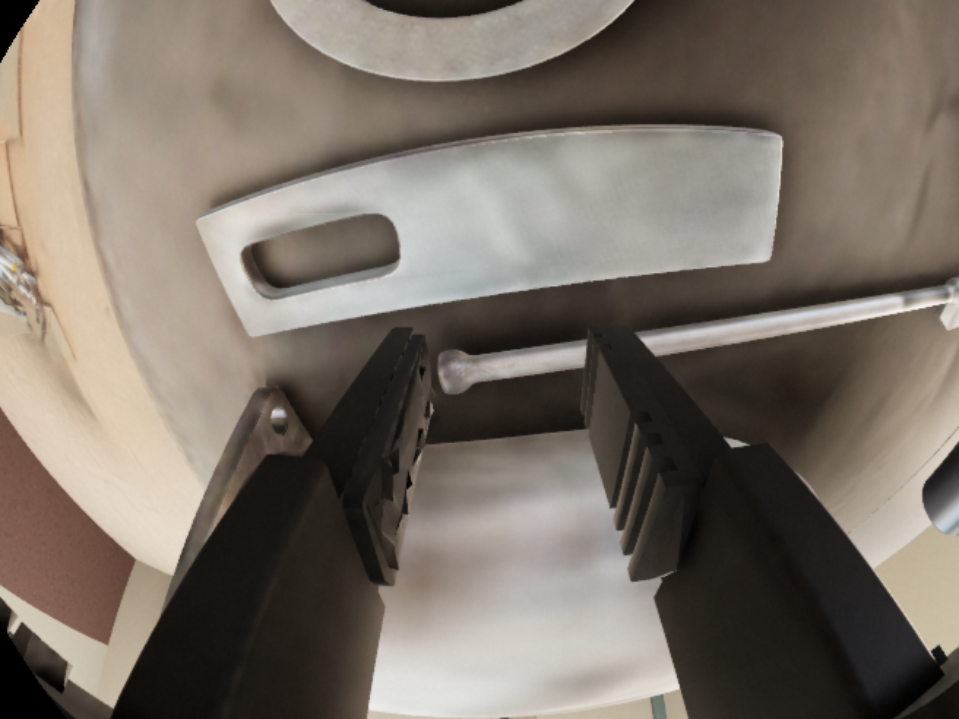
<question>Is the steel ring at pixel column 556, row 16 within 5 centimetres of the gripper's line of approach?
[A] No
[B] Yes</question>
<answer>A</answer>
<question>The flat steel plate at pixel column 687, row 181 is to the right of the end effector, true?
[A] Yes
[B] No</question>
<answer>A</answer>
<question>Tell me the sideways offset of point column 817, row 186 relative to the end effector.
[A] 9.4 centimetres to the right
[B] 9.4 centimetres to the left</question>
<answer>A</answer>
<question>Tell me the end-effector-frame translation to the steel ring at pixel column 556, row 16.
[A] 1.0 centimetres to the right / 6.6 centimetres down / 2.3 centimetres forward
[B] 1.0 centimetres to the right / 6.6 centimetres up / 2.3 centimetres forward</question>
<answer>B</answer>
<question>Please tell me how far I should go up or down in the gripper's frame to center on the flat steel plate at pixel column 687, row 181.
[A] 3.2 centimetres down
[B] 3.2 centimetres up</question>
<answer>B</answer>
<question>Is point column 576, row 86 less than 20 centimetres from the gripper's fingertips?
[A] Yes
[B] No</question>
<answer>A</answer>
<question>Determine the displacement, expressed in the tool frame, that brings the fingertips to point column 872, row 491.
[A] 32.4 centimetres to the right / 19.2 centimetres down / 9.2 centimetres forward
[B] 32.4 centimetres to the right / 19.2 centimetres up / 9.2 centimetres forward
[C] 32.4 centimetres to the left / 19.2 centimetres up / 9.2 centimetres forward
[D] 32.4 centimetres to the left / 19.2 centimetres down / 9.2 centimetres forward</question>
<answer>A</answer>
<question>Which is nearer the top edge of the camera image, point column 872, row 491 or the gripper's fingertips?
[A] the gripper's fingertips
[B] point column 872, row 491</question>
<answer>A</answer>
